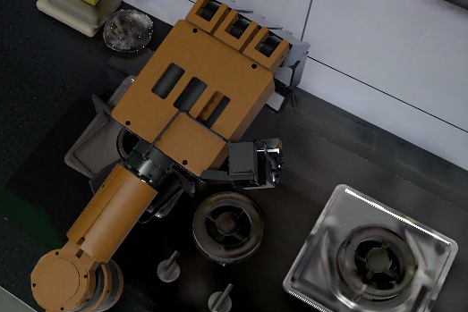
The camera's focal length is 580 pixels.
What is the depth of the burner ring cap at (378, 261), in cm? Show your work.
Real size ≈ 10.7 cm
Edge pixels: (350, 233), (405, 288)
Apparent size = √((405 - 350)² + (288 - 233)²) = 78 px
Distance from the camera = focal length × real size / apparent size = 580 × 10.7 / 78 = 79.6 cm
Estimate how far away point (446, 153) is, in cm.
95.2
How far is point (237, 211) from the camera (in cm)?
90.6
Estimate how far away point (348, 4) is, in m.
0.811
